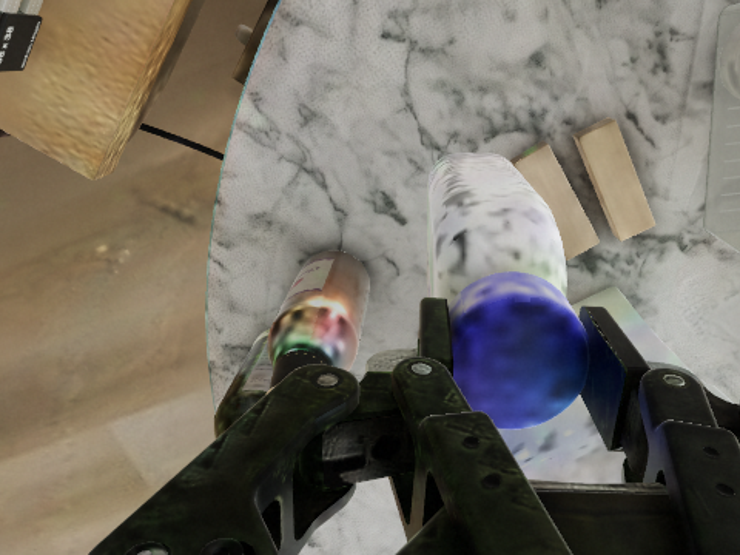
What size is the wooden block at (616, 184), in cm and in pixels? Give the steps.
Physical size ≈ 7.7 cm
Endpoints: (593, 124), (636, 234)
Size in pixels = √((636 - 593)² + (234 - 124)²) = 118 px
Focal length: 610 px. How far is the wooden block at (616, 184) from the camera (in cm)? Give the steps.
Depth = focal length · physical size / size in pixels = 610 · 7.7 / 118 = 39.8 cm
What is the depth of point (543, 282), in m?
0.161
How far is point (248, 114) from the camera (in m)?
0.381
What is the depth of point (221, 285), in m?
0.421
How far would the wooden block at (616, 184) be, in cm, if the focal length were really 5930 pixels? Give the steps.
Depth = focal length · physical size / size in pixels = 5930 · 7.7 / 118 = 387.0 cm
